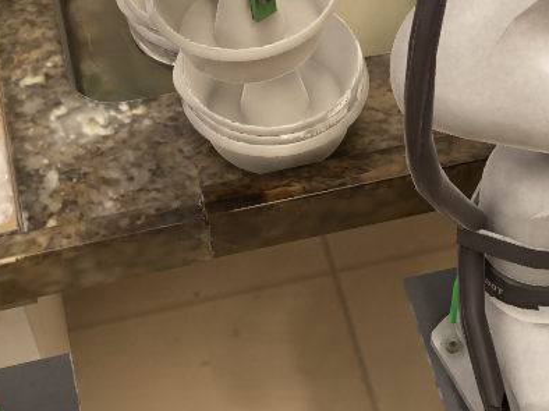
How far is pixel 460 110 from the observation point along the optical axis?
45.44 inches

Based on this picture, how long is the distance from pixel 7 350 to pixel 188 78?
465 millimetres

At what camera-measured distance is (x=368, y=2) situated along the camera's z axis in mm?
1833

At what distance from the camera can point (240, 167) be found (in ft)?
5.211

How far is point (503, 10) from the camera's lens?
1.107 metres

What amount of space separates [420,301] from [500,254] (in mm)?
197

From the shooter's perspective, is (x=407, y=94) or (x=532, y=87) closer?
(x=407, y=94)

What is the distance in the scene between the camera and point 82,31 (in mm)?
1833

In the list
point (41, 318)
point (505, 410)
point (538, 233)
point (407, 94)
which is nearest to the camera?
point (407, 94)

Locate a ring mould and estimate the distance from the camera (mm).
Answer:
(148, 45), 1772 mm

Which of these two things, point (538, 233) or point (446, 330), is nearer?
point (538, 233)

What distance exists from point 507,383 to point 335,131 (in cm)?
32.5

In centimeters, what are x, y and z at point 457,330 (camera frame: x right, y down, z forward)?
(16.7, 11.4, 142.9)

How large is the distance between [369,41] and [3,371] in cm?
60.6

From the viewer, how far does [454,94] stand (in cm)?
114.8

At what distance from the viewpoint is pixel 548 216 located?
48.16 inches

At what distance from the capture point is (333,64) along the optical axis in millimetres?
1613

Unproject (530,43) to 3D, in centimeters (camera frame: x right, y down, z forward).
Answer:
(18.3, -11.6, 112.2)
